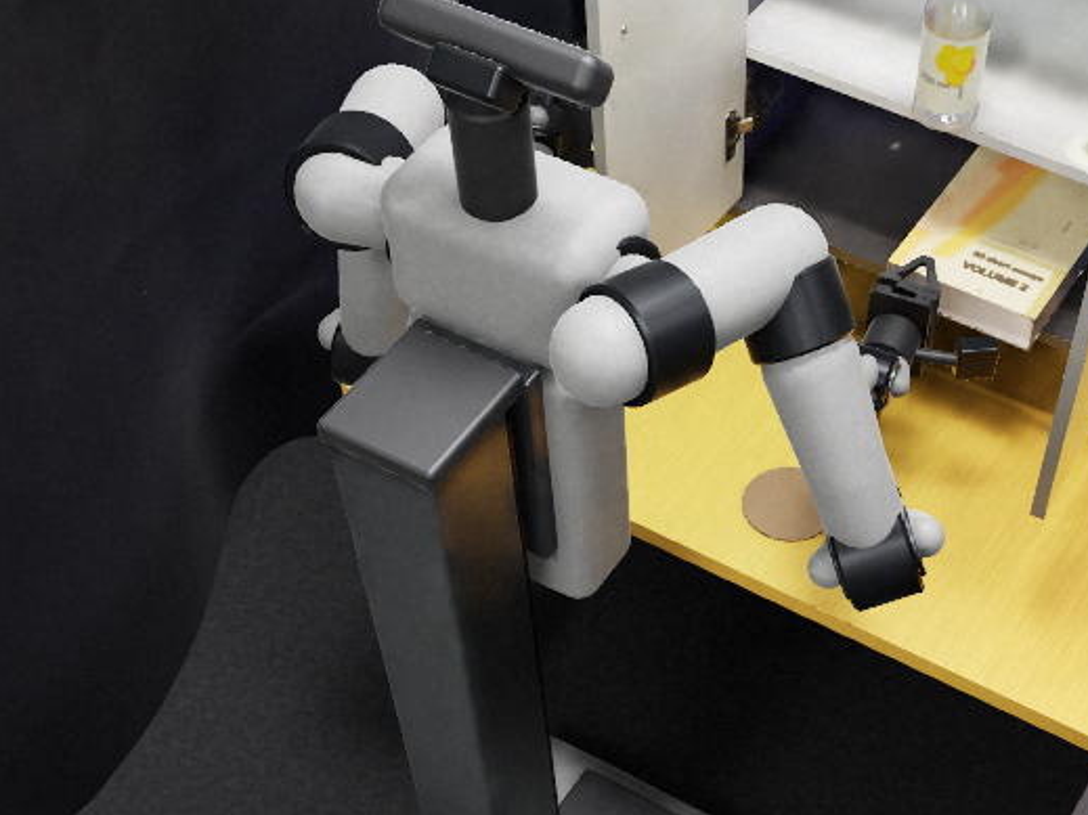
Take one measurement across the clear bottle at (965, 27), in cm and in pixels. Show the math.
Actual size ≈ 6.4 cm
Opposite edges: (922, 22), (989, 30)
Apparent size = √((989 - 922)² + (30 - 22)²) = 67 px
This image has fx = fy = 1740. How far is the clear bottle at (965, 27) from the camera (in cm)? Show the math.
Distance = focal length × actual size / apparent size = 1740 × 6.4 / 67 = 166.2 cm
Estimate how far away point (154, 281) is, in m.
2.294
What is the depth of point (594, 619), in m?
2.739
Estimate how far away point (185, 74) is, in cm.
220.3
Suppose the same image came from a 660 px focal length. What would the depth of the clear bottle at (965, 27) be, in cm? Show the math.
Distance = focal length × actual size / apparent size = 660 × 6.4 / 67 = 63.0 cm
